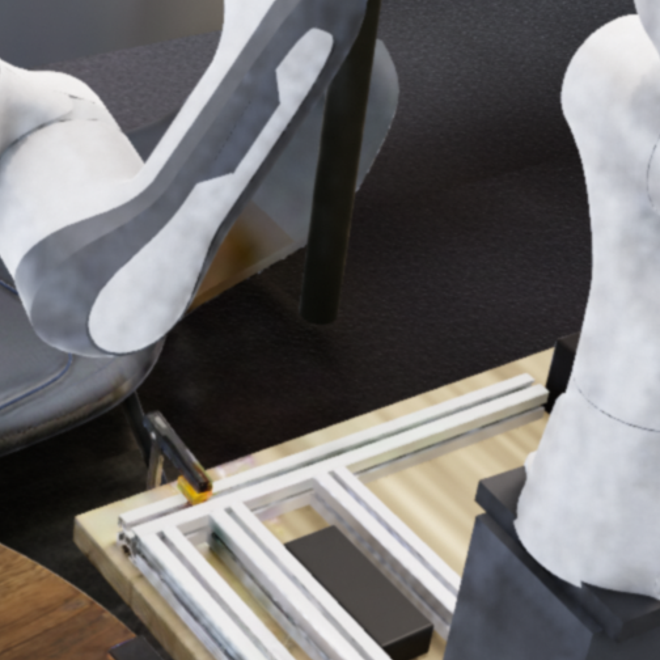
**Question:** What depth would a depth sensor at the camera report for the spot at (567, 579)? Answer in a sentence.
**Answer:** It's about 136 centimetres away.

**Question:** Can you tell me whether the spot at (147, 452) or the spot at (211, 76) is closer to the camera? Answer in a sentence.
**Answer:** The closer one is the spot at (211, 76).

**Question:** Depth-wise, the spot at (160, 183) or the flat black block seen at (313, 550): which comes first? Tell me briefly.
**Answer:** Should be the spot at (160, 183).

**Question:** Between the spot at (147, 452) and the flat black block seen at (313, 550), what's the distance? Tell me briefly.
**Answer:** ~132 centimetres

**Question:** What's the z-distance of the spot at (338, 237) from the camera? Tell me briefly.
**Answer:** About 198 centimetres.

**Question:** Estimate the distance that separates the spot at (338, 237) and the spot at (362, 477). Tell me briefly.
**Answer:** ~29 centimetres

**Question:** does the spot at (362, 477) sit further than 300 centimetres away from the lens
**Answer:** no

